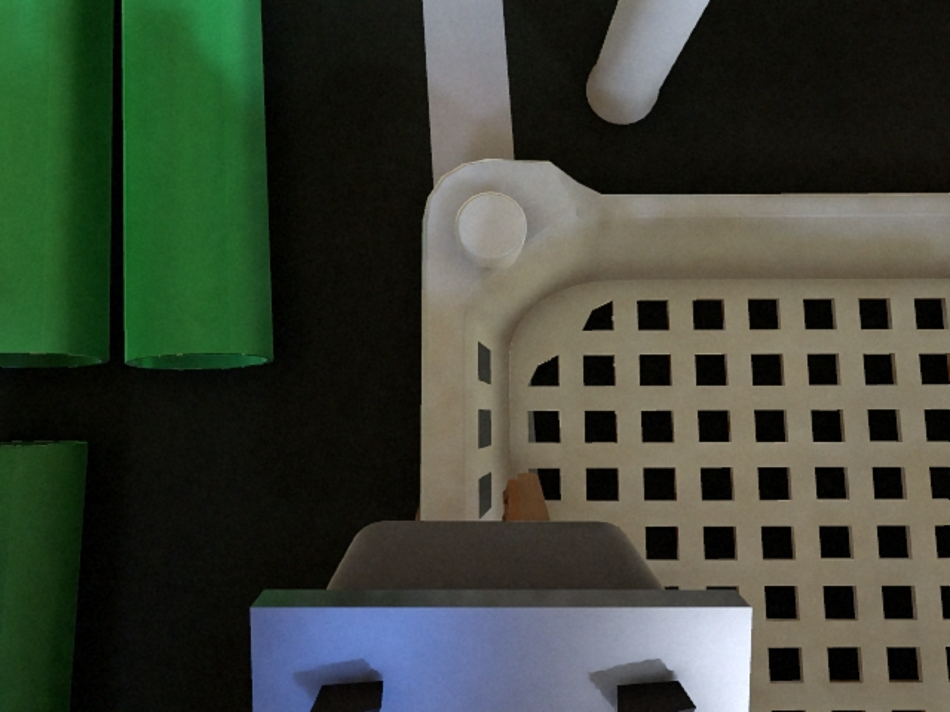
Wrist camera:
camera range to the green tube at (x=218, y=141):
12.3 cm
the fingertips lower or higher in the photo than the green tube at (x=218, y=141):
lower
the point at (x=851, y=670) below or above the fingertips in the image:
below
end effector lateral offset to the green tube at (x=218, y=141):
5.7 cm left
